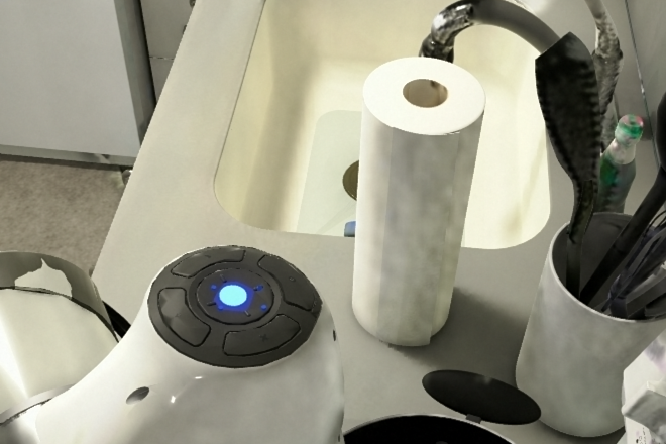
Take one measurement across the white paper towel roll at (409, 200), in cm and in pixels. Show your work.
True size ≈ 9.9 cm
Opposite edges: (357, 191), (467, 210)
Size in pixels = √((467 − 357)² + (210 − 191)²) = 112 px
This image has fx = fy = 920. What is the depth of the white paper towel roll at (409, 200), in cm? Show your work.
Distance = focal length × true size / size in pixels = 920 × 9.9 / 112 = 81.3 cm
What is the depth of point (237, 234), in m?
1.018
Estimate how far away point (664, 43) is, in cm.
115.2
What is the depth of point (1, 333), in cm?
39.6
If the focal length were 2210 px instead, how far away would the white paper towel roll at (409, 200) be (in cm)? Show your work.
Distance = focal length × true size / size in pixels = 2210 × 9.9 / 112 = 195.3 cm
